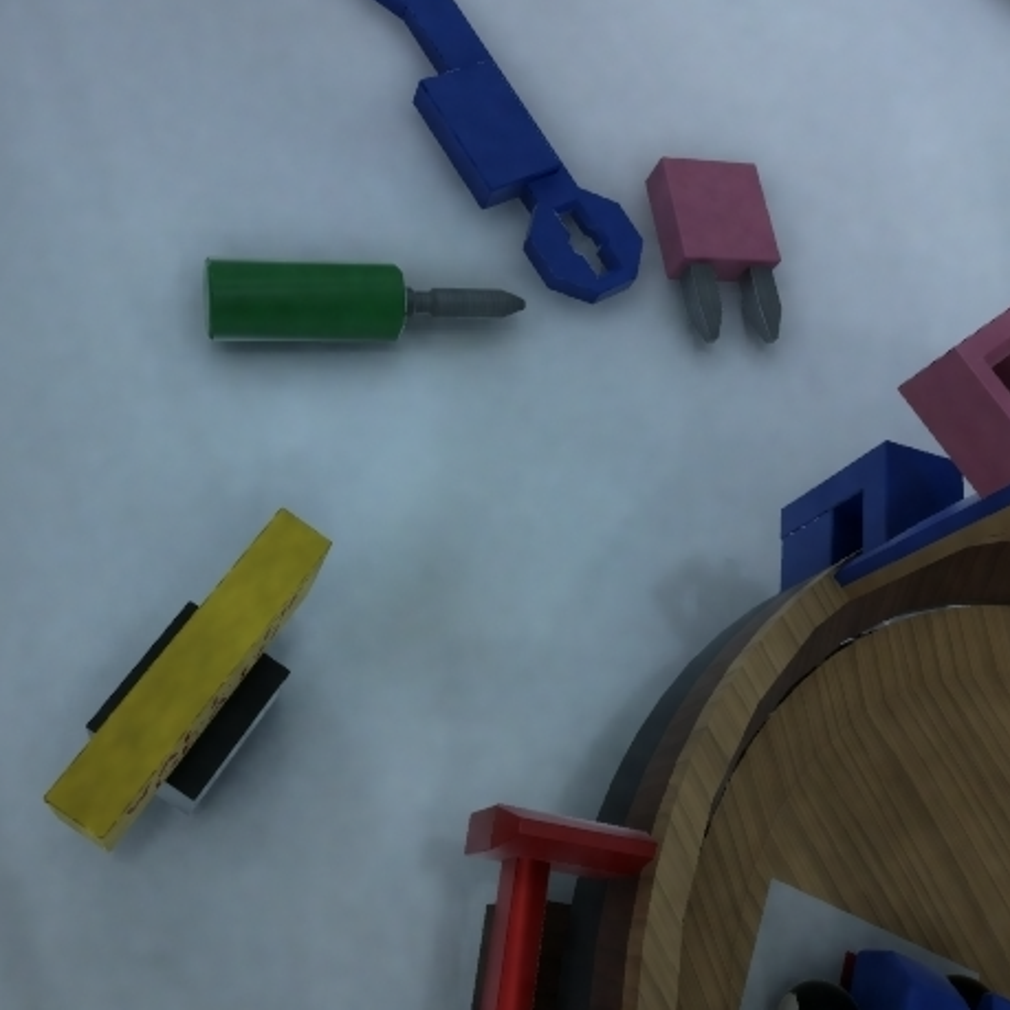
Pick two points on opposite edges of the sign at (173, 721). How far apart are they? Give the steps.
Physical size ~ 5.4 cm
Opposite edges: (87, 838), (316, 531)
Size in pixels = sqrt((316 - 87)**2 + (838 - 531)**2) = 383 px
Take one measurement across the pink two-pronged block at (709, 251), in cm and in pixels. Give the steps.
Physical size ~ 3.1 cm
Opposite edges: (664, 262), (774, 236)
Size in pixels = sqrt((774 - 664)**2 + (262 - 236)**2) = 113 px
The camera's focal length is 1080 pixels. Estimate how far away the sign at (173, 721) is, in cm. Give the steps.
Depth = focal length * physical size / size in pixels = 1080 * 5.4 / 383 = 15.2 cm
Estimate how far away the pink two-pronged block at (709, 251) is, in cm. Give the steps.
Depth = focal length * physical size / size in pixels = 1080 * 3.1 / 113 = 29.6 cm
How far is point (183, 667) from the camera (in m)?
0.159
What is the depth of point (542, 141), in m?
0.282
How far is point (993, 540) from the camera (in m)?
0.205
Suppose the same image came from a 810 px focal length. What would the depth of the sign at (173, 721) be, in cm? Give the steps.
Depth = focal length * physical size / size in pixels = 810 * 5.4 / 383 = 11.4 cm
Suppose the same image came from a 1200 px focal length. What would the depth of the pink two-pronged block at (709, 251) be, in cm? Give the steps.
Depth = focal length * physical size / size in pixels = 1200 * 3.1 / 113 = 32.9 cm
